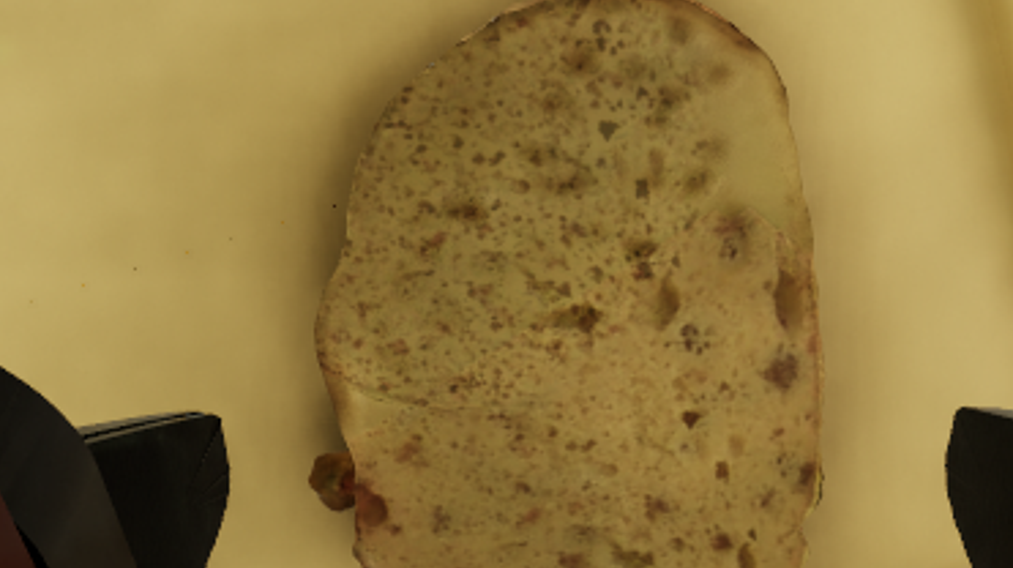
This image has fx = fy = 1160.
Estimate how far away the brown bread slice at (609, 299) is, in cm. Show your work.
Real size ≈ 7.6 cm
Opposite edges: (320, 299), (818, 299)
Size in pixels = 818 − 320 = 498 px
Depth = focal length × real size ÷ size in pixels = 1160 × 7.6 ÷ 498 = 17.7 cm
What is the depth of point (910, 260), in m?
0.199
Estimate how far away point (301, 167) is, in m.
0.194
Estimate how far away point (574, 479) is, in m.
0.187
